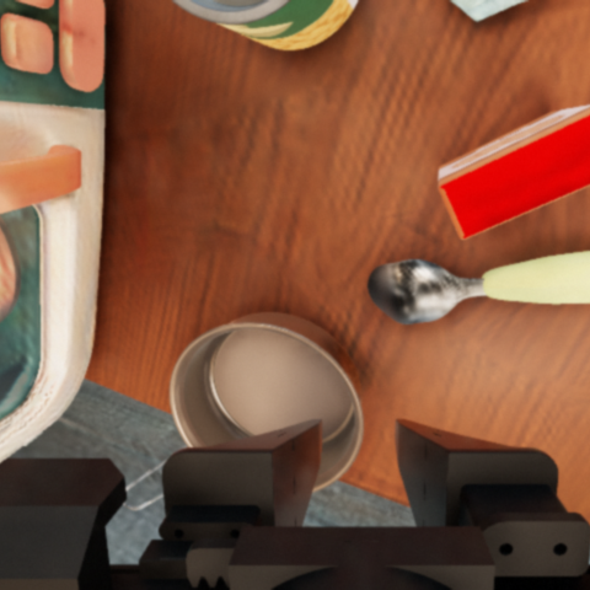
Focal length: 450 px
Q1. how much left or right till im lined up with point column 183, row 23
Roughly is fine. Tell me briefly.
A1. Close to 7 centimeters left.

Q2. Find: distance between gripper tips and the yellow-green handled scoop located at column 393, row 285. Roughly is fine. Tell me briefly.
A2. I'd put it at 6 centimeters.

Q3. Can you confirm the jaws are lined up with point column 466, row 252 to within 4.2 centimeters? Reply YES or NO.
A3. NO

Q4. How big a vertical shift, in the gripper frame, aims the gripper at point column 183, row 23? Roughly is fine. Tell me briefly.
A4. Approximately 17 centimeters up.

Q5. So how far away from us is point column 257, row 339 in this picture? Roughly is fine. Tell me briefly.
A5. It's 23 centimeters away.

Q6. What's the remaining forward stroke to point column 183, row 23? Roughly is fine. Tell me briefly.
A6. Estimated 3 centimeters.

